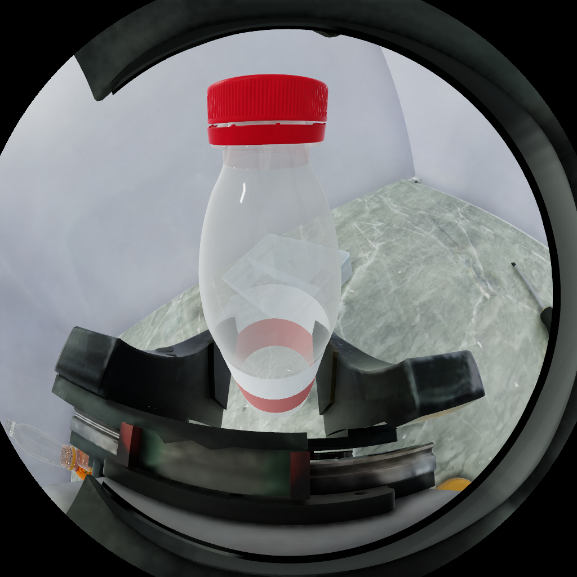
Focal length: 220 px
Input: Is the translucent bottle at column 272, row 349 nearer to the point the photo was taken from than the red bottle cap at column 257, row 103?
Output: nope
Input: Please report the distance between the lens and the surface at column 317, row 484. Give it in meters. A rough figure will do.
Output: The surface at column 317, row 484 sits about 0.03 m away.
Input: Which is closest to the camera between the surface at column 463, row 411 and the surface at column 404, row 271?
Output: It's the surface at column 463, row 411.
